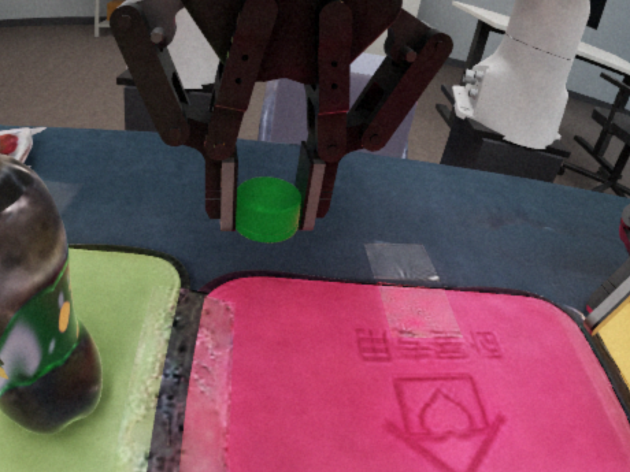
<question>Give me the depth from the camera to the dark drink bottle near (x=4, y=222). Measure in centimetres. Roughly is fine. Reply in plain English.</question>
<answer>The distance from the camera to the dark drink bottle near (x=4, y=222) is 13 cm.</answer>
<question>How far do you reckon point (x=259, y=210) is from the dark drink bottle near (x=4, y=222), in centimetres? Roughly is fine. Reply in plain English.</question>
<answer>The dark drink bottle near (x=4, y=222) lies at a distance from point (x=259, y=210) of about 10 cm.</answer>
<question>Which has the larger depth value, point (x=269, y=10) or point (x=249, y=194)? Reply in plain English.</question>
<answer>Of point (x=269, y=10) and point (x=249, y=194), the camera is farther from point (x=249, y=194).</answer>
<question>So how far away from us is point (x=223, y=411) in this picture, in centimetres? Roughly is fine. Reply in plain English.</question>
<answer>Point (x=223, y=411) has a depth from the camera of 22 cm.</answer>
